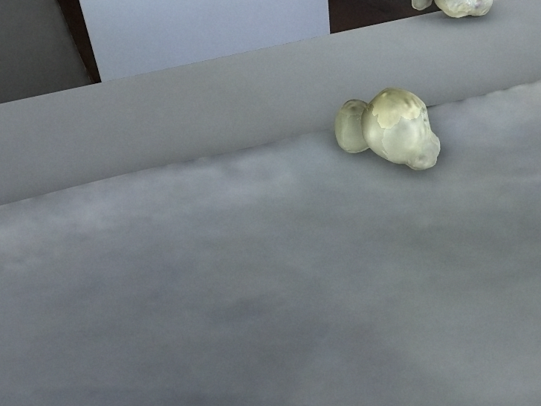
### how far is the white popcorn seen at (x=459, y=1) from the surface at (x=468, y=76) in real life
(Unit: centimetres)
Just about 5.6 cm.

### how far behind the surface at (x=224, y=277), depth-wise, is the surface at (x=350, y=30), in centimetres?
Something like 11.6 cm.

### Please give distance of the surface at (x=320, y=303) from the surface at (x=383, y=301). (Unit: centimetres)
I get 0.8 cm.

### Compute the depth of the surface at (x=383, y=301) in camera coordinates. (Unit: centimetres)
It's about 7.7 cm away.

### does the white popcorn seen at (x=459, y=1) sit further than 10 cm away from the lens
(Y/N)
Y.

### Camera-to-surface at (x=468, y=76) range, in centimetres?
Its depth is about 15.1 cm.

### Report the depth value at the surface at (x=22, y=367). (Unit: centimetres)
Depth: 7.6 cm.

